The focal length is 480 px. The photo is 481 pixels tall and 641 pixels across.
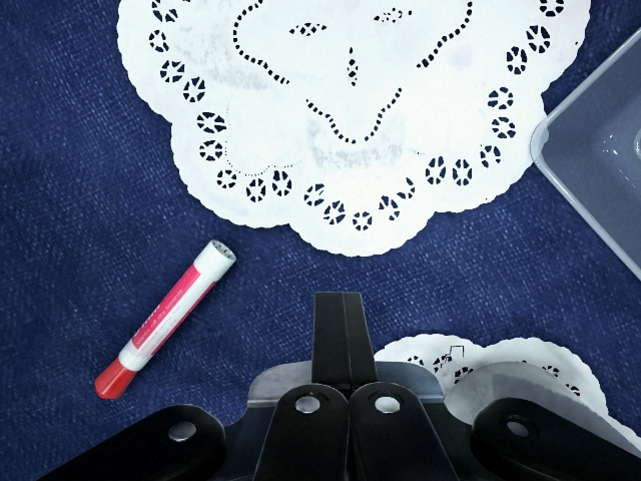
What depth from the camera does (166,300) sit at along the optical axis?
277 mm

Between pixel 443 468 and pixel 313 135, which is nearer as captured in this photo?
pixel 443 468

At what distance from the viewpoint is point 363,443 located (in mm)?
67

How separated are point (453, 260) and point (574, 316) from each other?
0.273 feet

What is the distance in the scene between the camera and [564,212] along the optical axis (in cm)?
28.1

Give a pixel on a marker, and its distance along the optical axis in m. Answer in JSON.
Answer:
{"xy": [162, 323], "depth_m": 0.277}

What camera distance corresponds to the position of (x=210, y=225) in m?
0.286

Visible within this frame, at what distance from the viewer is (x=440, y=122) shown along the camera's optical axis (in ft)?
0.884

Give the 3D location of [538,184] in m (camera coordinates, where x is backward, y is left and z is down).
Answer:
(-0.279, -0.127, -0.033)

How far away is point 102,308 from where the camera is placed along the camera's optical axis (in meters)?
0.292

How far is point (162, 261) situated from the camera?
11.45 inches

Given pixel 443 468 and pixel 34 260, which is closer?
pixel 443 468

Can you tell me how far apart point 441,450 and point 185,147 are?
241 millimetres

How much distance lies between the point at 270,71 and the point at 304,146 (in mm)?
46

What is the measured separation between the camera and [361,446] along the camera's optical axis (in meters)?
0.067

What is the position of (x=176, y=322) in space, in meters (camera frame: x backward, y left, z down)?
(-0.279, 0.085, 0.048)

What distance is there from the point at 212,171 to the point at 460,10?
16.2cm

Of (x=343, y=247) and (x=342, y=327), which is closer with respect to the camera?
(x=342, y=327)
